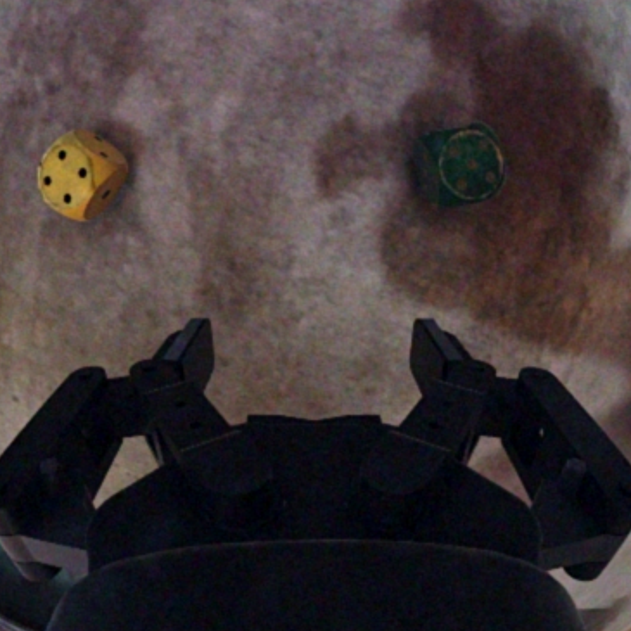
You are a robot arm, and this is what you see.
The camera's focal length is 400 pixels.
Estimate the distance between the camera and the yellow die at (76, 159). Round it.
0.22 m.
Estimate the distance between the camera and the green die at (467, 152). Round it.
0.22 m.
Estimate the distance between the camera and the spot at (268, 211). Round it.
0.28 m.
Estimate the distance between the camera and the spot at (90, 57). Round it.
0.23 m.
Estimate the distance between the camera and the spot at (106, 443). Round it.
0.10 m.
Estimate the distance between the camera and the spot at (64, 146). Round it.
0.21 m.
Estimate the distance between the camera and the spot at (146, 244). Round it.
0.29 m.
